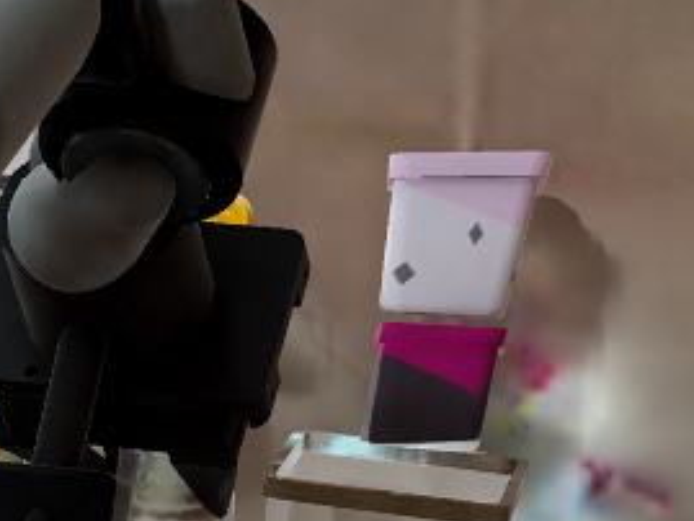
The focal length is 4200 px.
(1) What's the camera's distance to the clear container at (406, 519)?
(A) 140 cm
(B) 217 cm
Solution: A
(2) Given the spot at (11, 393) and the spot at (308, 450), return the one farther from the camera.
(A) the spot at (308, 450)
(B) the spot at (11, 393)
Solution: A
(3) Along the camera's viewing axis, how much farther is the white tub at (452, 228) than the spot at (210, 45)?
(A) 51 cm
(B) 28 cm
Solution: B
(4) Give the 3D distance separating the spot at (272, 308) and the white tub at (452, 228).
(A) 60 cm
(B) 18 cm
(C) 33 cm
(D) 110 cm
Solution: B
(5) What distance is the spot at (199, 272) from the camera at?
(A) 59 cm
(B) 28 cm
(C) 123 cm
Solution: C
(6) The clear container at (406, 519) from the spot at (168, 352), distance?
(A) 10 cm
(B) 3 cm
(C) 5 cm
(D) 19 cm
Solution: D
